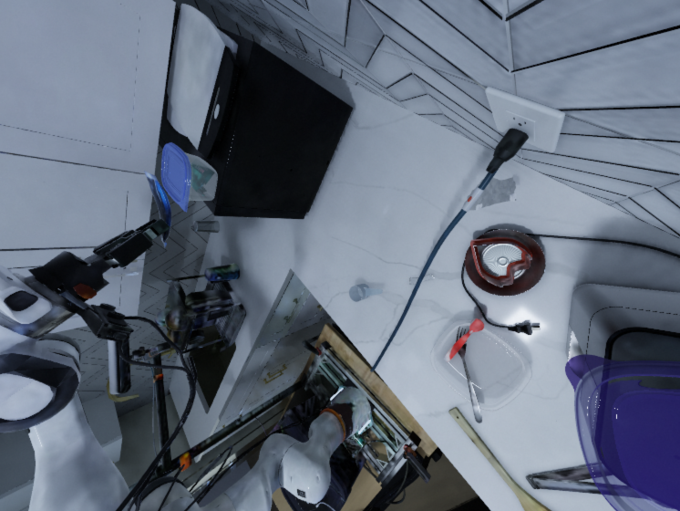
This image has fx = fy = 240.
estimated depth of the spot at 675,99 (m): 0.137
camera-to-socket @ 530,120 distance (m): 0.248
estimated 3D distance, the clear container @ 205,173 to the spot at 671,94 (m): 0.640
the clear container @ 205,173 z distance from camera (m): 0.536
the spot at 221,408 camera depth (m): 1.438
depth of the spot at 553,416 (m): 0.466
